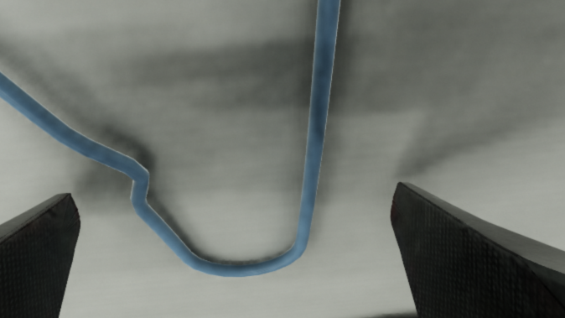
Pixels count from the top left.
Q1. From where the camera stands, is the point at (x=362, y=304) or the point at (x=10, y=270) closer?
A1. The point at (x=10, y=270)

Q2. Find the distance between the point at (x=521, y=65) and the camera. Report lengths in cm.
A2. About 12.9 cm

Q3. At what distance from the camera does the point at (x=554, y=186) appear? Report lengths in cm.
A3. About 17.1 cm

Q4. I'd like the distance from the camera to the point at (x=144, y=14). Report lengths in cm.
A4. About 10.8 cm

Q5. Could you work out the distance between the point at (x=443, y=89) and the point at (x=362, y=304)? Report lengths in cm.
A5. About 12.3 cm

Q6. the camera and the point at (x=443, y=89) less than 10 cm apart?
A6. No

